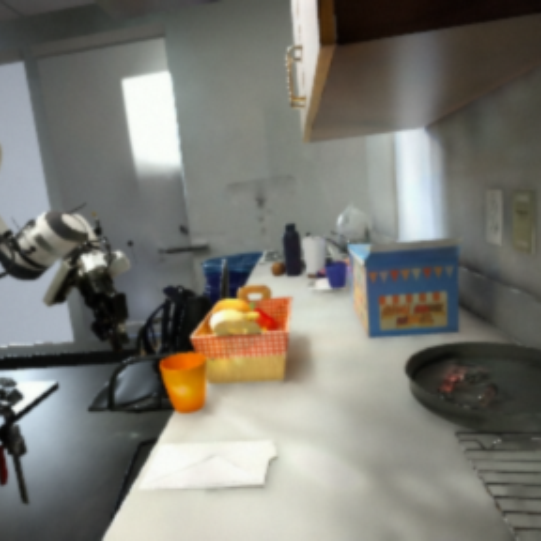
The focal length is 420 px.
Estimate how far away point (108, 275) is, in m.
0.957
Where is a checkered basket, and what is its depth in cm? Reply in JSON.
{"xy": [228, 350], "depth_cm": 75.1}
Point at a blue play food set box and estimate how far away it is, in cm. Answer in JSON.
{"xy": [382, 305], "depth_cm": 91.5}
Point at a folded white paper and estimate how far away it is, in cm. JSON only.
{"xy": [245, 474], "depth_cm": 50.0}
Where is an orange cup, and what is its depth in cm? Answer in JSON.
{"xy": [186, 395], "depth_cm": 66.7}
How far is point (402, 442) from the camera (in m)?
0.540
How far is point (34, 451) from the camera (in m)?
2.270
